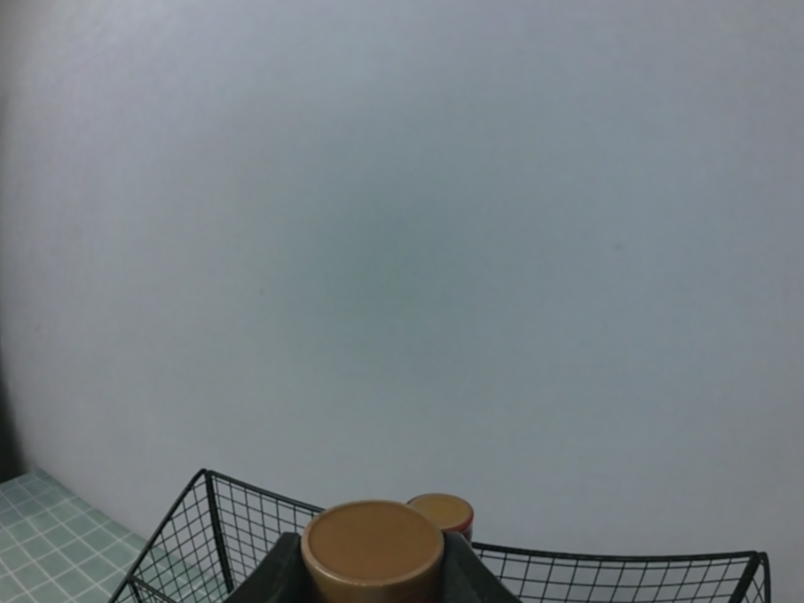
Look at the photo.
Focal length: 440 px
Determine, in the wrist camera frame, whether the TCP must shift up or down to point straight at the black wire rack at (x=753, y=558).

down

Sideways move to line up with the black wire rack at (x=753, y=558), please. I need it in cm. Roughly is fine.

right: 20

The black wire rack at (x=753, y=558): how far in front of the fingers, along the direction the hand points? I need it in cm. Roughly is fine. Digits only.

3

